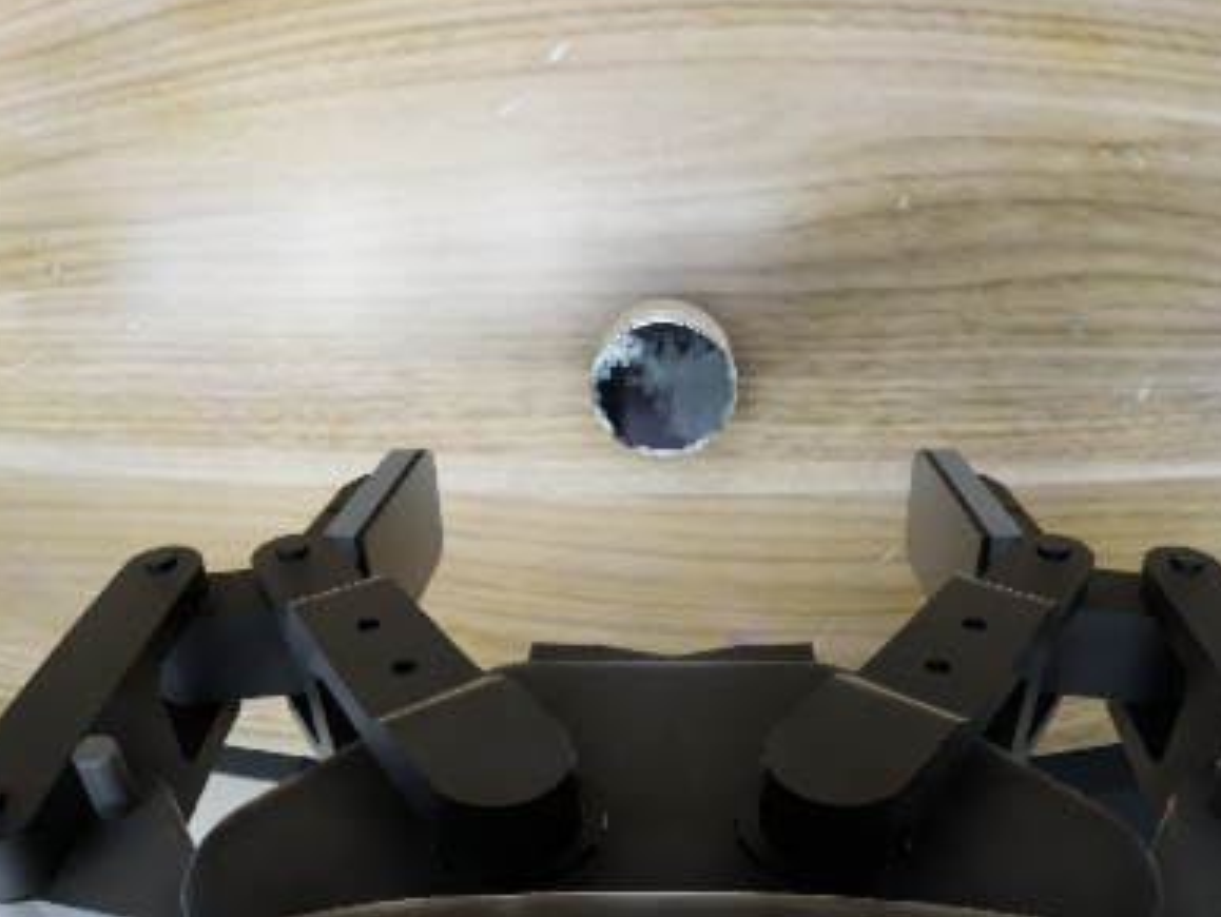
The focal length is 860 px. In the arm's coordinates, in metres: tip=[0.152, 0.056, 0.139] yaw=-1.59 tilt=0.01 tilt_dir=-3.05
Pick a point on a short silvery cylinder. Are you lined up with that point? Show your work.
Short silvery cylinder: pixel (662, 384)
Spot straight below the gripper: (674, 400)
Error right in the picture ≈ -0.003 m
Error up in the picture ≈ 0.004 m
Picture right, in the arm's axes = (cos(yaw), sin(yaw)) = (cos(-1.59), sin(-1.59)) = (-0.019, -1.000)
Picture up, in the arm's axes = (-sin(yaw), cos(yaw)) = (1.000, -0.019)
Move = error right · picture right + error up · picture up = -0.003 · (-0.019, -1.000) + 0.004 · (1.000, -0.019) = (0.004, 0.003) m
Target = tip + move = (0.152, 0.056) + (0.004, 0.003) = (0.156, 0.059) m
Length of the move = √(0.004² + 0.003²) = 0.005 m
Lined up (within 0.02 m)? 0.005 < 0.02, so yes
